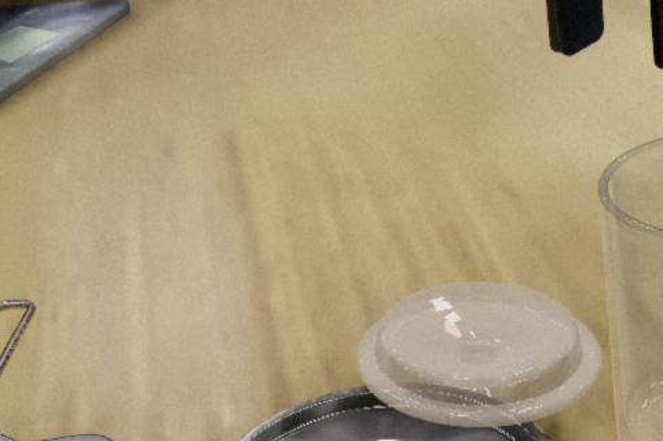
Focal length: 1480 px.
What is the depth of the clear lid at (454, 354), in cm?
54.1
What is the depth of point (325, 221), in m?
0.716
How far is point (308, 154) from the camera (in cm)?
79.5
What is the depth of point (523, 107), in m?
0.813
